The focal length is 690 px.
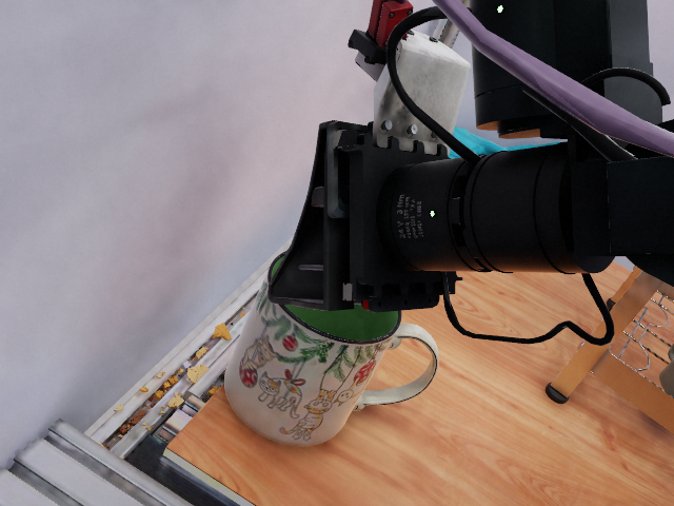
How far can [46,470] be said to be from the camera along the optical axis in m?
0.416

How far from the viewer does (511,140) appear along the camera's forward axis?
40.25 inches

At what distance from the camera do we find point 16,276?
0.324m

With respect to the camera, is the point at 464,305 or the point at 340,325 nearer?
the point at 340,325

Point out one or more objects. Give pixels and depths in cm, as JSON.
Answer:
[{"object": "silver metal dish rack", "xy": [626, 386], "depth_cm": 62.9}, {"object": "container", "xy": [268, 376], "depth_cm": 47.3}]

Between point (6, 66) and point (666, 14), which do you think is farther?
point (666, 14)

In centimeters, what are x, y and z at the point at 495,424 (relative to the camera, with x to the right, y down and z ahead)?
(14.1, 15.2, 61.1)

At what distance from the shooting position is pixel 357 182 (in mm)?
348

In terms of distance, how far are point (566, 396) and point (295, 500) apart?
12.75 inches

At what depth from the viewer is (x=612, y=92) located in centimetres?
26.2

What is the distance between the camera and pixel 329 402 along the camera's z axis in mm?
479

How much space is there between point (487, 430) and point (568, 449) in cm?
8.4

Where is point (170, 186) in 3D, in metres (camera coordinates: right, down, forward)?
(-0.105, -0.042, 0.433)

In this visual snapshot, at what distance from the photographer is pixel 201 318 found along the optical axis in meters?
0.671

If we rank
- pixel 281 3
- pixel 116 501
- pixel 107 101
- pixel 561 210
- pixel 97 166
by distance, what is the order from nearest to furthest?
pixel 561 210, pixel 107 101, pixel 97 166, pixel 116 501, pixel 281 3

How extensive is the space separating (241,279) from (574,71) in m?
0.516

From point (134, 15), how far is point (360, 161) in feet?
0.410

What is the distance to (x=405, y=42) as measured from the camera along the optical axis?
0.350m
